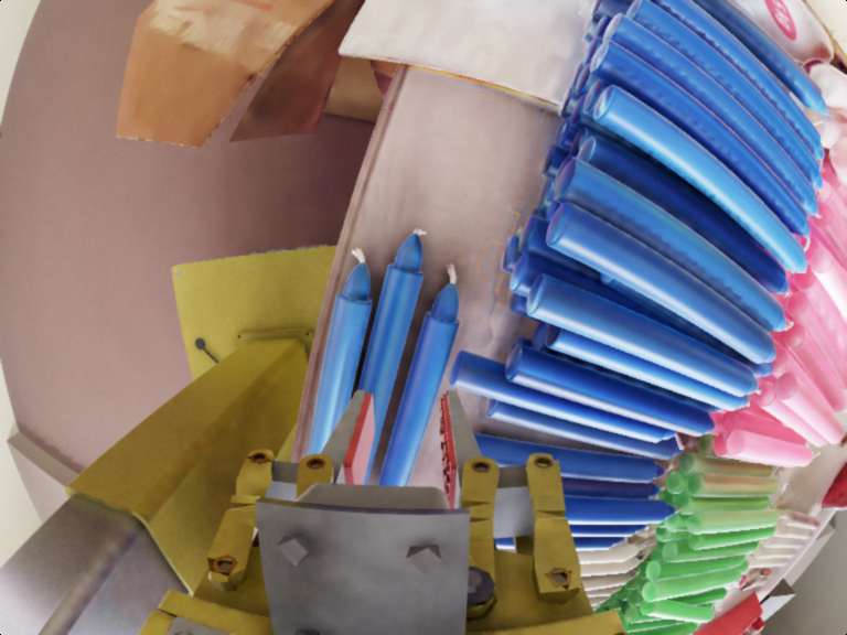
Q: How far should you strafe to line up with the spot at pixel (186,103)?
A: 25.2 centimeters to the left.
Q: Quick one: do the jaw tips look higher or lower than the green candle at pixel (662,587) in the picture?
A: Higher.
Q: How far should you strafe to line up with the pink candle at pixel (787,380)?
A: 30.2 centimeters to the right.
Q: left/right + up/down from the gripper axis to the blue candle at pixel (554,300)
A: 7.2 centimeters to the right and 5.2 centimeters up.
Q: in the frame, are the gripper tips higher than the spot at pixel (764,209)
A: No.
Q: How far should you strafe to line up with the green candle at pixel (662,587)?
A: 24.4 centimeters to the right.
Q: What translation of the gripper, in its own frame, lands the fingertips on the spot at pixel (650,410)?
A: 16.2 centimeters to the right, 2.7 centimeters down and 3.6 centimeters forward.
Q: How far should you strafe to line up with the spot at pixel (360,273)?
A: 3.1 centimeters to the left.
